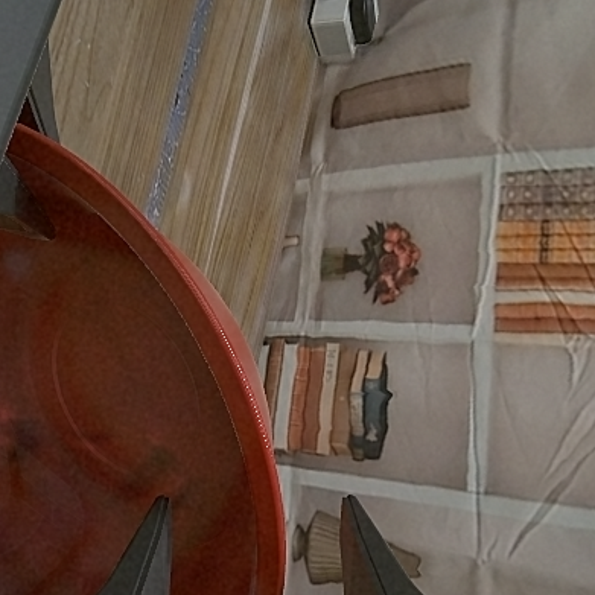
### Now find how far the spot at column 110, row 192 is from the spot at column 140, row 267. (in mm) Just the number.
63

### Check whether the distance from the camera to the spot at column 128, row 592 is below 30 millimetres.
No

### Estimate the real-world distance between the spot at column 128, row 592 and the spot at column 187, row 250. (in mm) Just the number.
415

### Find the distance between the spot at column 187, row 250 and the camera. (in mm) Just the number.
480

